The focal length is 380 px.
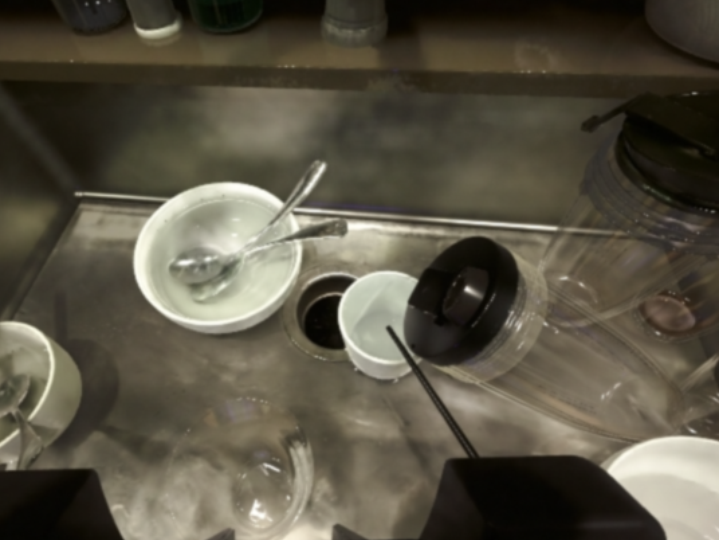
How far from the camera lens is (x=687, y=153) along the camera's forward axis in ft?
0.840

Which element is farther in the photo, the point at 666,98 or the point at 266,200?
the point at 266,200

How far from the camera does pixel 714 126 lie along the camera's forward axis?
0.259 m

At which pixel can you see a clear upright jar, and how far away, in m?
(624, 229), 0.272 m

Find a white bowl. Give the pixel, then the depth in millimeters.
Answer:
(232, 277), 365 millimeters

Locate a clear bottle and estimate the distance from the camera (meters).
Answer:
(570, 340), 0.265 meters

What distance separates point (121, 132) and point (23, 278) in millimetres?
201

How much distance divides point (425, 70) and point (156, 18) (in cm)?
24.0

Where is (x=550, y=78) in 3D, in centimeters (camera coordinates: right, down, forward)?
(14.0, -14.6, 31.8)

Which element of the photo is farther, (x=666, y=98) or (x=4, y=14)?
(x=4, y=14)

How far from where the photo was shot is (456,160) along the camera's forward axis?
1.325ft

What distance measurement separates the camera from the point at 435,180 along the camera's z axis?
1.399ft

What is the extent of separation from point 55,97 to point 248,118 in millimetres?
203

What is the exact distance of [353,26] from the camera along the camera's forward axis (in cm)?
31.6

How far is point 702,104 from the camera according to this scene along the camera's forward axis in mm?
277

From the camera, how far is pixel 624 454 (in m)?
0.290

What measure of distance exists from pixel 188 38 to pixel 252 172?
14.1cm

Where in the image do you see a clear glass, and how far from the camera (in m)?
[251, 454], 0.307 m

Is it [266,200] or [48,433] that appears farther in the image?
[266,200]

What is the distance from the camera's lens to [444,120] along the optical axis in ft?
1.206

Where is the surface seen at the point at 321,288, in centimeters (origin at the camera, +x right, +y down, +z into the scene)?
(-5.1, 2.1, 45.7)
